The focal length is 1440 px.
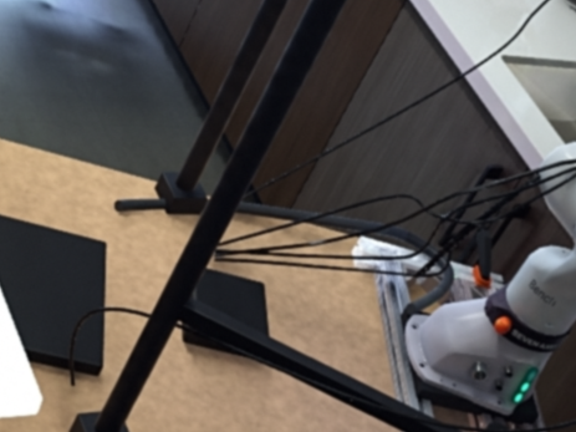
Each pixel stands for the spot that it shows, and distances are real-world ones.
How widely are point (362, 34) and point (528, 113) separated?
0.54m

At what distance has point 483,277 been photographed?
7.961 ft

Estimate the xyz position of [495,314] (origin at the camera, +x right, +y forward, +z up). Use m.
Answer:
(0.310, 2.146, -0.147)

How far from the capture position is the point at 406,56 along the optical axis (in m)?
3.02

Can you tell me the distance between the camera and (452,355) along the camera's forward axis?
7.042 ft

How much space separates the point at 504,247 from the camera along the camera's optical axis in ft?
9.07

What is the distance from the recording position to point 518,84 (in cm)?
281.5

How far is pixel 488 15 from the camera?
298.2 cm

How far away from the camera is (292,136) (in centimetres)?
337.7

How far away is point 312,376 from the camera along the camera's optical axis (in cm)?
171.9

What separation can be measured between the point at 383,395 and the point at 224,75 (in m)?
2.01

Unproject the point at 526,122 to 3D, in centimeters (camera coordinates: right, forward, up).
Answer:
(45.3, 271.6, 17.7)

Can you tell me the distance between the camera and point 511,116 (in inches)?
106.86

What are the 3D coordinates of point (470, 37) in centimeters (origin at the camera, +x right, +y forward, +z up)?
(36.8, 287.6, 35.8)
